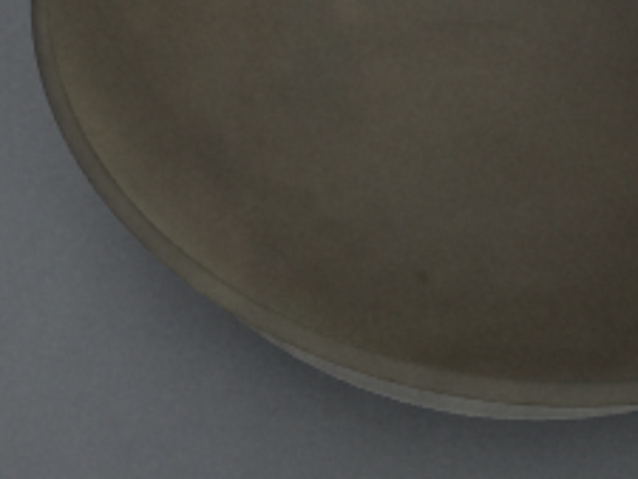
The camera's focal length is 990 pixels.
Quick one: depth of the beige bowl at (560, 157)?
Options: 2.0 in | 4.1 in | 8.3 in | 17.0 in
8.3 in
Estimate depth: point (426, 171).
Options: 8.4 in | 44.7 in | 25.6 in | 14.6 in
8.4 in
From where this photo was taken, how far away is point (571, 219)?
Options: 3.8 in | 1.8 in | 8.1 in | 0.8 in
8.1 in
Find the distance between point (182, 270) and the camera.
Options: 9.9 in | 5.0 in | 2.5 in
5.0 in
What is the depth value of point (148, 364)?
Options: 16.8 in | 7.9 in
7.9 in
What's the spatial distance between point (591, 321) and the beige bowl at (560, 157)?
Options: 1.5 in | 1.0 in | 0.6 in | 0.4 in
1.5 in
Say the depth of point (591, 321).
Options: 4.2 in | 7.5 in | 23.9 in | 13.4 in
7.5 in
